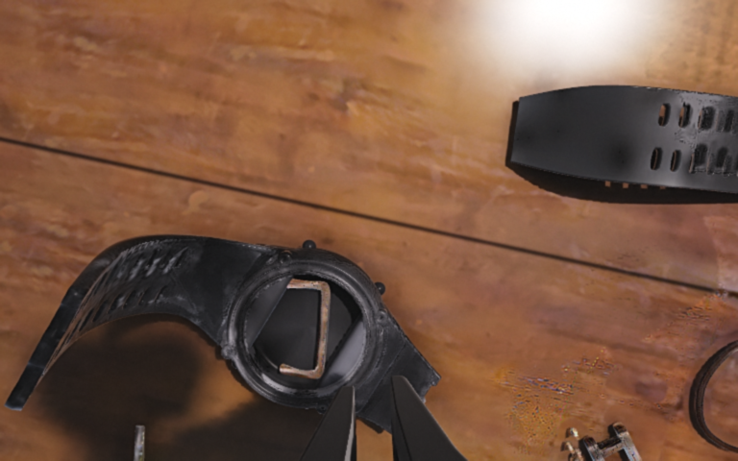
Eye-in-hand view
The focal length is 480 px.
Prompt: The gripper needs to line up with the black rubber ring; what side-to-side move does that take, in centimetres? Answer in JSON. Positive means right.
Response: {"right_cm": 11}

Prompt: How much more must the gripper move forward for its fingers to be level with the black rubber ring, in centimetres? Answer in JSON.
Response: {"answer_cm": 3}

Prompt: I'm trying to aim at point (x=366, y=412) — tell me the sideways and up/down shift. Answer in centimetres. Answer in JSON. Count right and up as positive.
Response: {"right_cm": 0, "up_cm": -3}

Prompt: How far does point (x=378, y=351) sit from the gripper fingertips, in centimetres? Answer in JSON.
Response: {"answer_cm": 3}

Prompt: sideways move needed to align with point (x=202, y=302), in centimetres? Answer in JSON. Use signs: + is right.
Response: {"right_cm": -5}

